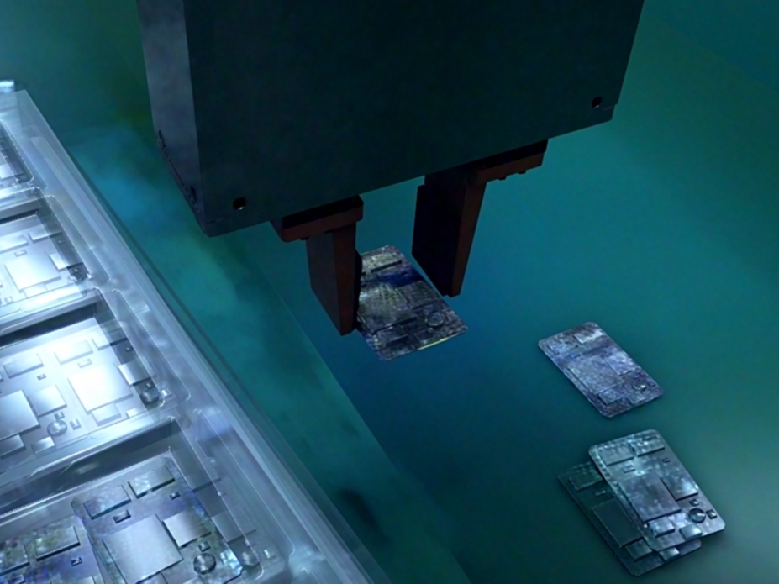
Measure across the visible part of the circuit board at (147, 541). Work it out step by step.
Physical span ≈ 3.5 cm
Opposite edges: (104, 565), (205, 510)
Apparent span = √((205 - 104)² + (565 - 510)²) = 115 px
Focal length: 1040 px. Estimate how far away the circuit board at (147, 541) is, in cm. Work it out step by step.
Depth = focal length · physical span / apparent span = 1040 · 3.5 / 115 = 31.7 cm
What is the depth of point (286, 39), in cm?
26.3
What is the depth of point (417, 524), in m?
0.44
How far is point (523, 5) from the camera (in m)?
0.30
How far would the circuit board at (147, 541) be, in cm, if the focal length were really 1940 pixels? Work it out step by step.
Depth = focal length · physical span / apparent span = 1940 · 3.5 / 115 = 59.0 cm
